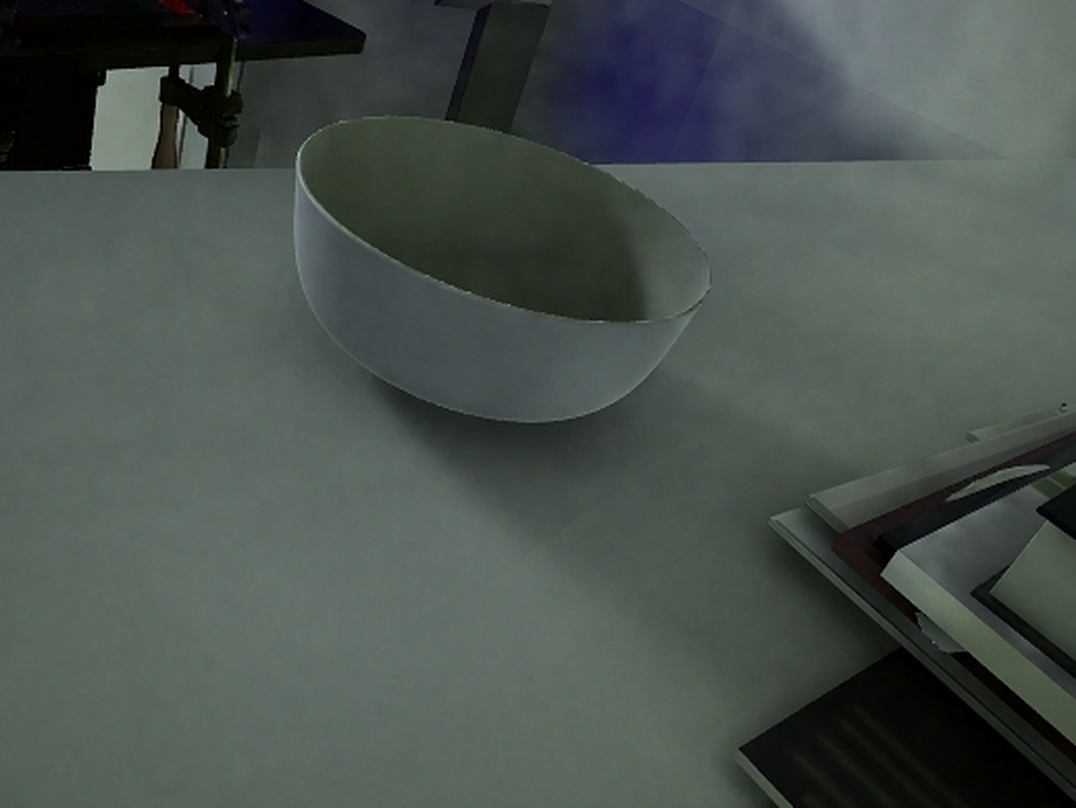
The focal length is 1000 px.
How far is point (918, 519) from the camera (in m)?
0.35
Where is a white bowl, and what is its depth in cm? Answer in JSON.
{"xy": [504, 240], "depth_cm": 48.3}
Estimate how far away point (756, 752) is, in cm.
27.1
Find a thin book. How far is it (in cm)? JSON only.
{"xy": [935, 588], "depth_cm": 30.6}
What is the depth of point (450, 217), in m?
0.48
